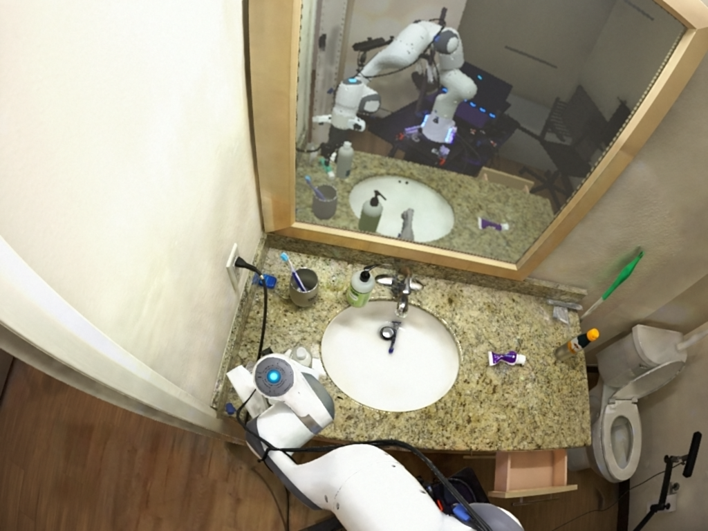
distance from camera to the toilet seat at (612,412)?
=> 52.2 inches.
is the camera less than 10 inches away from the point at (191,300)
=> No.
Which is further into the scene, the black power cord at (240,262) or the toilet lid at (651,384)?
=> The toilet lid.
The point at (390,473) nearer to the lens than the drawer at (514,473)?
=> Yes.
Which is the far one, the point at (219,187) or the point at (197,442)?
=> The point at (197,442).
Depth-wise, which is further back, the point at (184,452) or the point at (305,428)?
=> The point at (184,452).
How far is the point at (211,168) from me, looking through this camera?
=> 22.2 inches.
